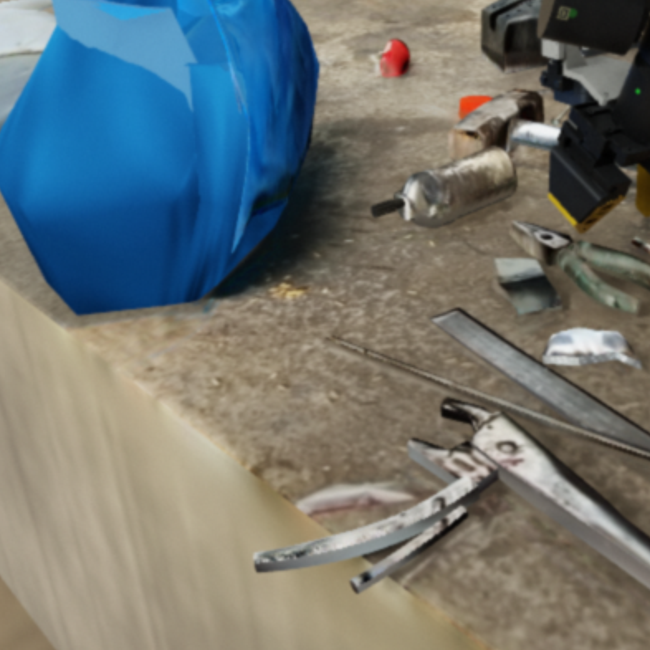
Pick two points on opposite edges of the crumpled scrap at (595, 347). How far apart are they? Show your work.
Physical span ≈ 5.9 cm
Edge pixels: (546, 345), (633, 349)
Apparent span = sqrt((633 - 546)^2 + (349 - 345)^2) = 87 px
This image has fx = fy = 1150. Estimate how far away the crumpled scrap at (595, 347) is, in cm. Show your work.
Distance = focal length * physical span / apparent span = 1150 * 5.9 / 87 = 78.0 cm
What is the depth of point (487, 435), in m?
0.72
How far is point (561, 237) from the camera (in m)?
0.94
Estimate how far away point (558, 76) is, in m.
0.88
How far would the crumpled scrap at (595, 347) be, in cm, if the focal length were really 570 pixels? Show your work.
Distance = focal length * physical span / apparent span = 570 * 5.9 / 87 = 38.7 cm
